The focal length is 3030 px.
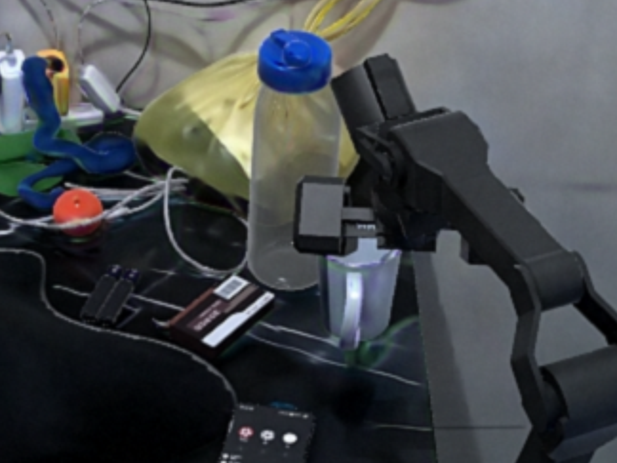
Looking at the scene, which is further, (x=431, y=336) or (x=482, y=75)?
(x=431, y=336)

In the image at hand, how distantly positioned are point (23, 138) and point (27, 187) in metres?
0.06

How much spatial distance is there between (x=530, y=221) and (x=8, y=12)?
923 millimetres

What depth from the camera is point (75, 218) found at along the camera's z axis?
2.87 metres

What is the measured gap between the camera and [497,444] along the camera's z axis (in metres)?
3.37

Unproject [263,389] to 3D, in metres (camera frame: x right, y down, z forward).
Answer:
(-0.040, 0.142, 2.727)

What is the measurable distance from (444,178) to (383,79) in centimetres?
13.9

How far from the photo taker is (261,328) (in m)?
2.79

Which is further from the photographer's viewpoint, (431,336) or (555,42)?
(431,336)

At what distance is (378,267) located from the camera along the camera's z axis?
8.931 feet

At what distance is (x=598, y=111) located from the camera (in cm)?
309.2

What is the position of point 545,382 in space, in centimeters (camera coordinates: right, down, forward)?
(16.9, 10.7, 216.0)

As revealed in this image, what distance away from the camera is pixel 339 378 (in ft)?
8.99

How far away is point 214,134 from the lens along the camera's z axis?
9.498 ft

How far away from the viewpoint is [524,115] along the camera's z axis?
3.09 m

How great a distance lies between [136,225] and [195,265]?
10.8 centimetres
